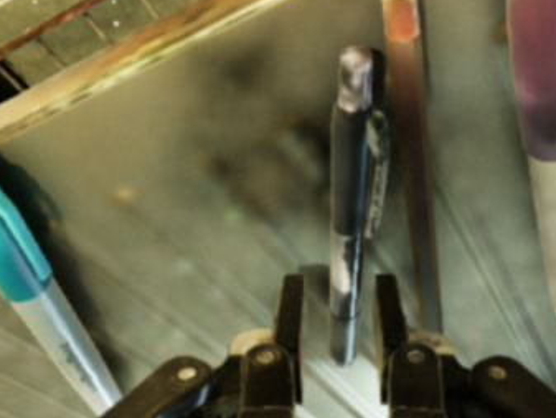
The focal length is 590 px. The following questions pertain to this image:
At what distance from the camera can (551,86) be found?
120 mm

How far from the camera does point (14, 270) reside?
177mm

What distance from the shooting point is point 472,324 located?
0.713 ft

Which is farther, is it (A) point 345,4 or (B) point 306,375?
(B) point 306,375

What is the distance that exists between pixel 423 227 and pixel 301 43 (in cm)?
6.5

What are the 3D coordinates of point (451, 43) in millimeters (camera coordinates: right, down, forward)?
(40, -38, 132)

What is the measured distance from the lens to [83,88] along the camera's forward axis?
150 mm

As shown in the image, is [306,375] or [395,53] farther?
[306,375]

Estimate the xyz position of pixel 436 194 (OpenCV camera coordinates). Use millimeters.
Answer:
(47, -4, 167)

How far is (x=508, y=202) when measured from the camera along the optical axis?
16.9 centimetres

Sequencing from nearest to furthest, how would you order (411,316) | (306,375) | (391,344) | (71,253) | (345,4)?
(345,4) < (391,344) < (71,253) < (411,316) < (306,375)

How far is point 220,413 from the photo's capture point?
0.141 m

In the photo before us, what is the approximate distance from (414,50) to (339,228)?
0.187 feet

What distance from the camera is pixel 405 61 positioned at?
0.420 ft

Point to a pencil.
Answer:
(416,124)

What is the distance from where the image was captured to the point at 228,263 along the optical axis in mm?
196

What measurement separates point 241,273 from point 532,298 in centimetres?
10.4

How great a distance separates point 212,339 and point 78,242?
0.069 meters
